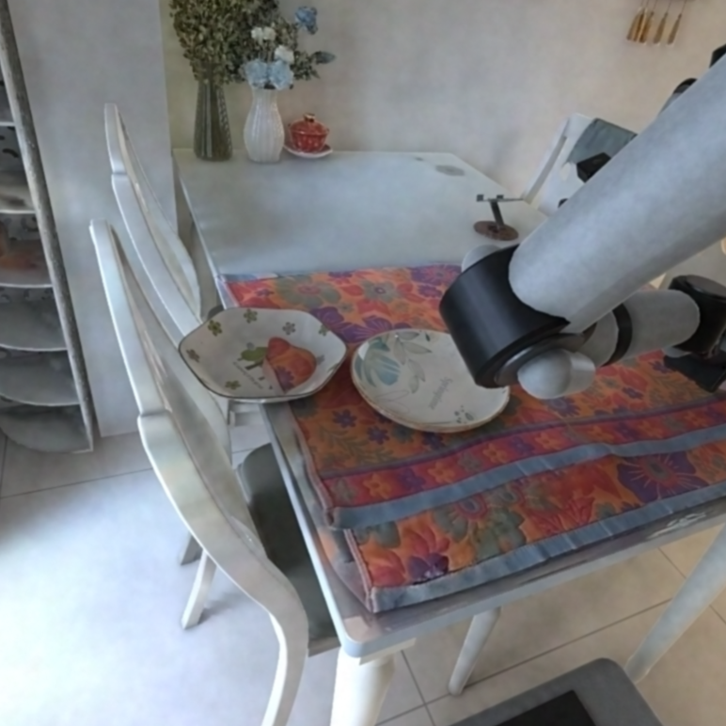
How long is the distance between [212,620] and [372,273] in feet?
2.708

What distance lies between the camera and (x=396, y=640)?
0.488 m

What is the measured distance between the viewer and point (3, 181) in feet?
4.120

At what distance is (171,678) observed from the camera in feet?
3.720

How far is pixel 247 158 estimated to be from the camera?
1.407m

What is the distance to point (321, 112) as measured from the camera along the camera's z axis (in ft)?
5.017

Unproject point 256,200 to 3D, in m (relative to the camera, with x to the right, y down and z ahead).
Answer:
(-0.222, -0.341, 1.195)

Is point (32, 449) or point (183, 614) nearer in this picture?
point (183, 614)

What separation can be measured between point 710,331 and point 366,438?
368 millimetres

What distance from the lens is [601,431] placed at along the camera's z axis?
700 mm

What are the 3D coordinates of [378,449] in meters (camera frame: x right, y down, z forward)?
(0.018, 0.096, 0.632)

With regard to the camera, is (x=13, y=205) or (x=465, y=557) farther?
(x=13, y=205)

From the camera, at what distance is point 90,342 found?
1441mm

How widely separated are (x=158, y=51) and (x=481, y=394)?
0.945 m

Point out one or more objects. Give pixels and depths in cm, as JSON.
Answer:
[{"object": "green glass vase", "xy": [213, 126], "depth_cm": 131.6}, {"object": "green leafy stems", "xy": [207, 49], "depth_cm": 123.5}, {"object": "white vase", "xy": [267, 140], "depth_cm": 135.5}, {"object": "white angular plate", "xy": [226, 365], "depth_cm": 72.0}, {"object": "chair", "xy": [248, 505], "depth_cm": 93.0}]

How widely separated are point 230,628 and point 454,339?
1084mm

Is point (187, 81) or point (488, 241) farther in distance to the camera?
point (187, 81)

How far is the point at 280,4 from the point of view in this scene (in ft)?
4.415
